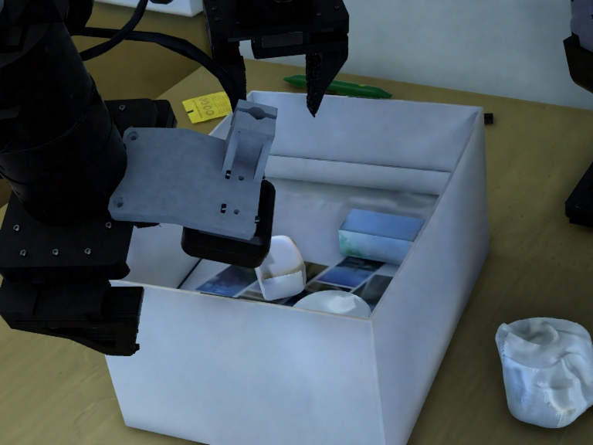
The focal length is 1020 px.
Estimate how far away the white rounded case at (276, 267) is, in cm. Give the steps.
Physical size ≈ 3.9 cm
Edges: (256, 274), (302, 259)
Size in pixels = √((302 - 256)² + (274 - 259)²) = 48 px
Depth = focal length · physical size / size in pixels = 1020 · 3.9 / 48 = 82.9 cm
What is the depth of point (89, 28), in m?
0.534
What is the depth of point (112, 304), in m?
0.486
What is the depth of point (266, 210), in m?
0.490
